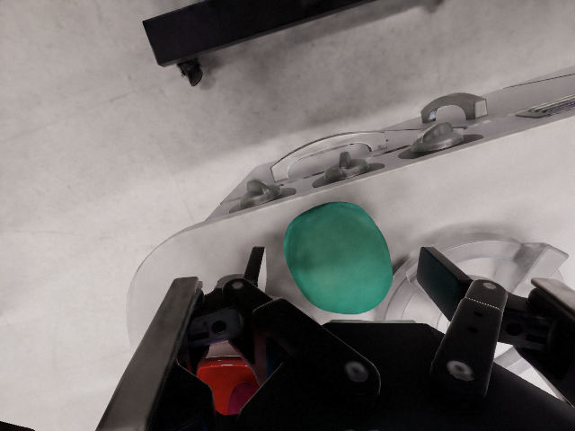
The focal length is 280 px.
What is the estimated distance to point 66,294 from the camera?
28.34 inches

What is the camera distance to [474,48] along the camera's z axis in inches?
21.06

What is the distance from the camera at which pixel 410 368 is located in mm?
75

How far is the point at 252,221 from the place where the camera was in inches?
7.49

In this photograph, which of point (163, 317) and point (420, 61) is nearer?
point (163, 317)

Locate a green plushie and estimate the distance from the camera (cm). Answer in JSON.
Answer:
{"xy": [346, 275], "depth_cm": 13.9}

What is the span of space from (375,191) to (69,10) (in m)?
0.699

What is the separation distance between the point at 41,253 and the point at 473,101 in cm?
92.3

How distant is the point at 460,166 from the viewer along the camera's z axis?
177mm

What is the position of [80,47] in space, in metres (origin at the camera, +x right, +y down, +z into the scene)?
(-0.411, -0.334, 0.546)

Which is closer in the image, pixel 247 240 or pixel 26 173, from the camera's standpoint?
pixel 247 240

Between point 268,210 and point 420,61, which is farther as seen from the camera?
point 420,61

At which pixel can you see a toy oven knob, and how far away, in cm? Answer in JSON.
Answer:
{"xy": [429, 140], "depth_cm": 21.4}

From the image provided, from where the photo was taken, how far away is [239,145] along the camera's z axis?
23.55 inches

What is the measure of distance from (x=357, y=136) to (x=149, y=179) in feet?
1.687

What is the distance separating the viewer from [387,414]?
63 mm

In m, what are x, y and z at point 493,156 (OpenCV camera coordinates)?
(0.131, -0.037, 0.175)

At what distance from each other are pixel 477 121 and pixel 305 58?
38.5cm

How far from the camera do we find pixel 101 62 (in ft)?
1.817
